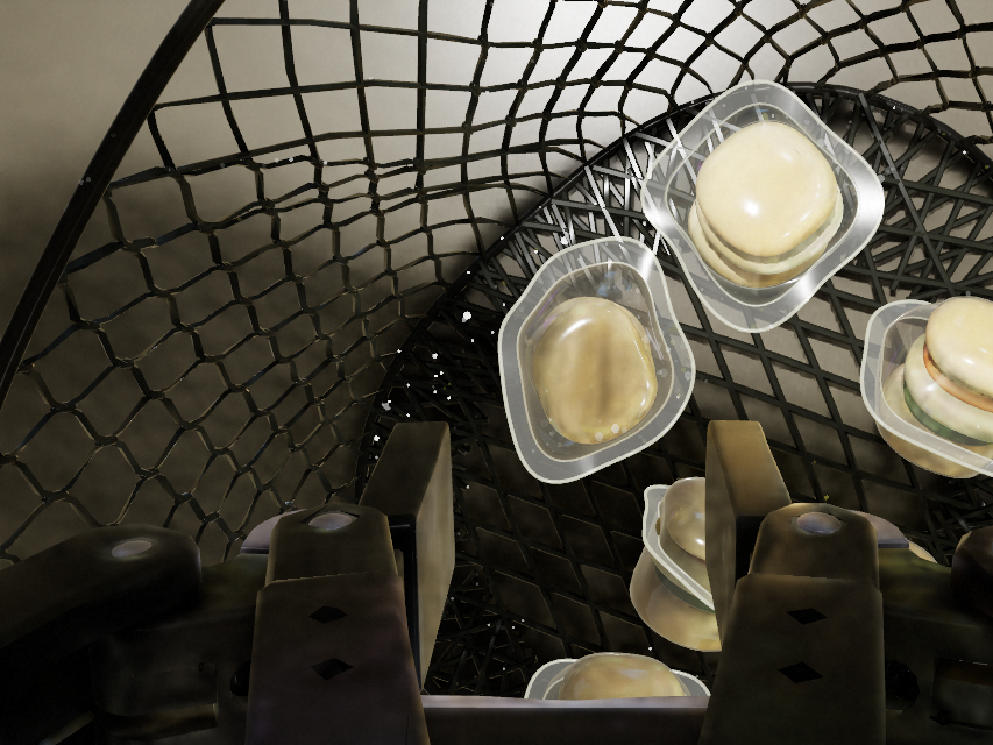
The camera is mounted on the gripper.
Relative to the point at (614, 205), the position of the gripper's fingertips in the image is lower.
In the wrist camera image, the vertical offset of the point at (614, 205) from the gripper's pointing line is 3 centimeters up.
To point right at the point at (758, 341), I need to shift 3 centimeters right and 0 centimeters up.
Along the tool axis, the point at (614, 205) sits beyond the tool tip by 9 centimeters.
